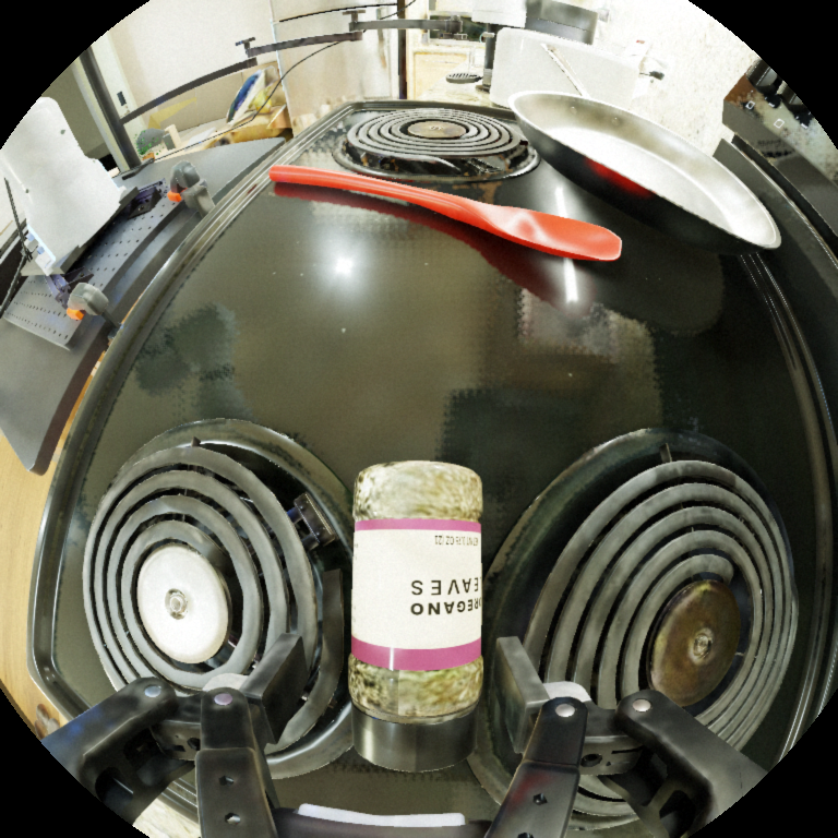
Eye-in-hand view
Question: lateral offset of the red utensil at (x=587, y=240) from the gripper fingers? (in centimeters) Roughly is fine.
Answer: 12 cm right, approximately.

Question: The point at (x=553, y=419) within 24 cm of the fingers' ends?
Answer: yes

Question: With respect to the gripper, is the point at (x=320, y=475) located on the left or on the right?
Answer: Left.

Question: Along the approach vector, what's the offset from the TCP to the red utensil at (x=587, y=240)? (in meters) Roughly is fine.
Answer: 0.07 m ahead.

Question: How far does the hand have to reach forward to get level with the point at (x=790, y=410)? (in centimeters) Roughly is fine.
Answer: 5 cm or so.

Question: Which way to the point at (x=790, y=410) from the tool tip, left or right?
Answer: Pretty sure it's right.

